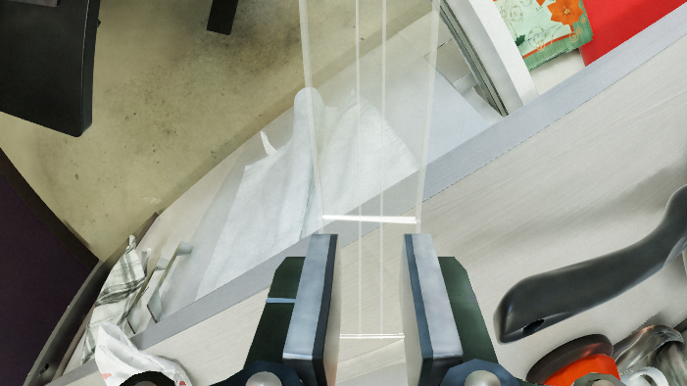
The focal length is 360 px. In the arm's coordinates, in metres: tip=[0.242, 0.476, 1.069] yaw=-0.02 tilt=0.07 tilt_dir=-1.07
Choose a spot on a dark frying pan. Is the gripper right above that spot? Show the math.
Dark frying pan: pixel (558, 295)
Spot straight below the gripper: (355, 16)
Error right in the picture ~ 0.091 m
Error up in the picture ~ -0.056 m
Picture right, in the arm's axes = (cos(yaw), sin(yaw)) = (cos(-0.02), sin(-0.02)) = (1.000, -0.020)
Picture up, in the arm's axes = (-sin(yaw), cos(yaw)) = (0.020, 1.000)
Move = error right * picture right + error up * picture up = 0.091 * (1.000, -0.020) + (-0.056) * (0.020, 1.000) = (0.090, -0.058) m
New position = tip + move = (0.242, 0.476) + (0.090, -0.058) = (0.332, 0.418) m
Length of the move = sqrt(0.090**2 + (-0.058)**2) = 0.107 m
Lined up (within 0.02 m)? 0.107 >= 0.02, so no
